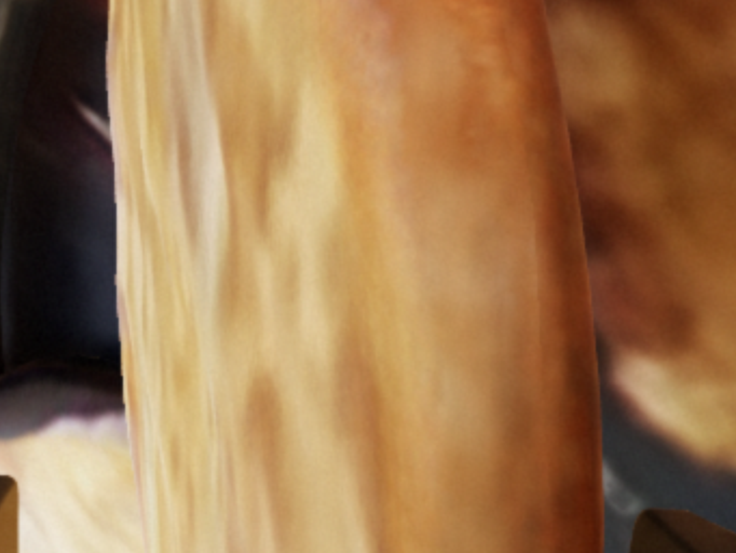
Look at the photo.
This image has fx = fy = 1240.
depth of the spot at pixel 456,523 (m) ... 0.087
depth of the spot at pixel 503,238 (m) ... 0.086
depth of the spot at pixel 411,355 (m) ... 0.089
